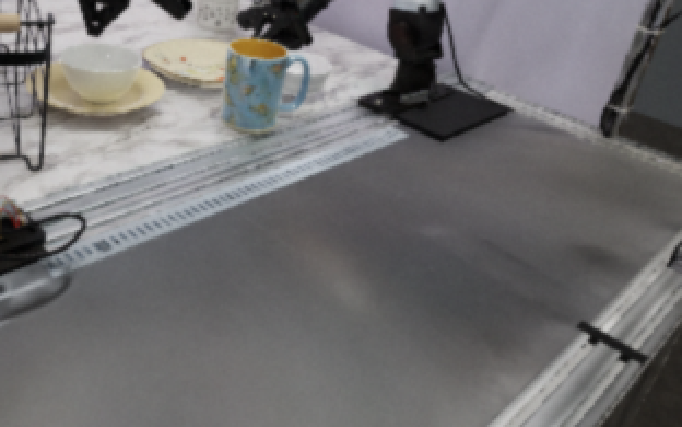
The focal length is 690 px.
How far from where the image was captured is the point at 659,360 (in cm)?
129.0

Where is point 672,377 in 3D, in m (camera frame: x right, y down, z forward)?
(0.832, 0.413, 1.956)

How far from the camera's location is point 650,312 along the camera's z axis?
794mm

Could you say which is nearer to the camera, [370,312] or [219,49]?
[370,312]

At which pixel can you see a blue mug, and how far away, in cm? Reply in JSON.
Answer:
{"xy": [254, 104], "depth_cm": 94.4}

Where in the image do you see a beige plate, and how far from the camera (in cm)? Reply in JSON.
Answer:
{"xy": [210, 58], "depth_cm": 118.4}

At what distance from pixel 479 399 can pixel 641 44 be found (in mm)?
758

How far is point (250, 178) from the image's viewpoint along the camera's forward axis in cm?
87.1

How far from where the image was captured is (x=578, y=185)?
1.033 meters

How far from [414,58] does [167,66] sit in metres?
0.403

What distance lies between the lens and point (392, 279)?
0.749 metres

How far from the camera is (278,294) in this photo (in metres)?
0.688

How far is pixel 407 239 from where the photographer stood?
82.1cm

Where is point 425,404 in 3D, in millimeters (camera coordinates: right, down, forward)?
(67, 157, 606)

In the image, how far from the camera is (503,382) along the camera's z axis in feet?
2.133

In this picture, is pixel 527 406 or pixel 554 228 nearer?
pixel 527 406

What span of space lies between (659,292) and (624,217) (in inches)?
6.41

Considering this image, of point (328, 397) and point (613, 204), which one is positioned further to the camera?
point (613, 204)

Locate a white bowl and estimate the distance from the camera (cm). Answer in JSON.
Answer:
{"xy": [116, 64], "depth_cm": 99.6}

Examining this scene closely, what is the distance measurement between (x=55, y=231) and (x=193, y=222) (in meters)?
0.149
